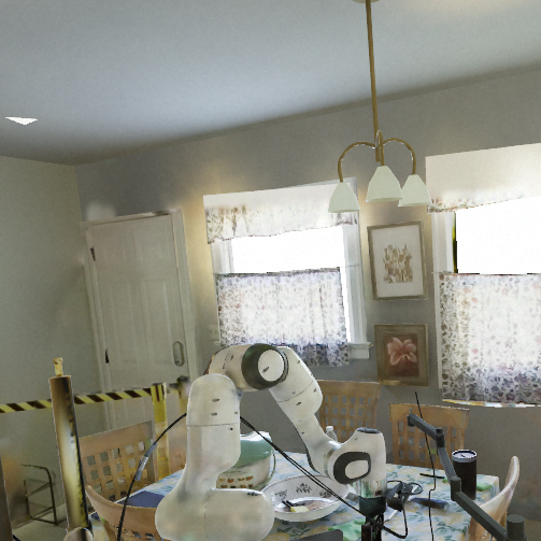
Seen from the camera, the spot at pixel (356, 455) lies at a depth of 1.3m.
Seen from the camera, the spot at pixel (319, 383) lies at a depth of 3.2m.
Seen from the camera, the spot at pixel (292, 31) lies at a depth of 2.2m.
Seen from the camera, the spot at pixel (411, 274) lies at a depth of 3.1m.
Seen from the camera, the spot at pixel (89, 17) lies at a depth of 2.1m.
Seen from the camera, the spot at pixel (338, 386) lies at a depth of 3.1m.
